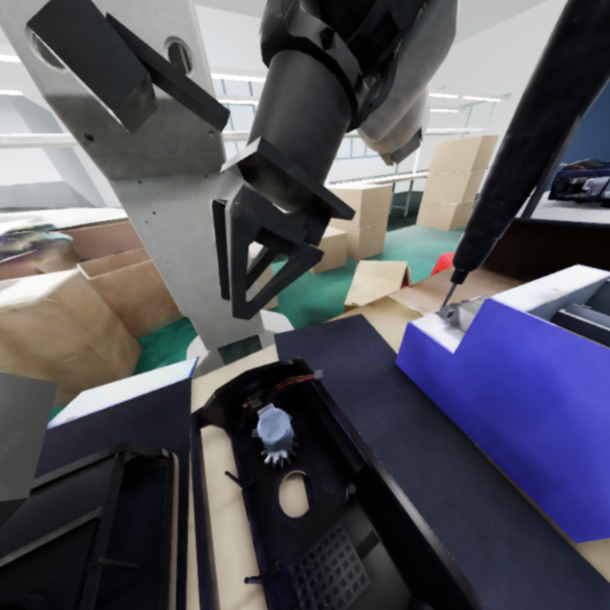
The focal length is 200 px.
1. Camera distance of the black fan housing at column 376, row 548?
about 0.125 meters
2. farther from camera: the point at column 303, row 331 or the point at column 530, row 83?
the point at column 303, row 331
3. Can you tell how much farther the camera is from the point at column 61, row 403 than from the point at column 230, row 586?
about 0.931 meters
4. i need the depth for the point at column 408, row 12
about 0.114 meters
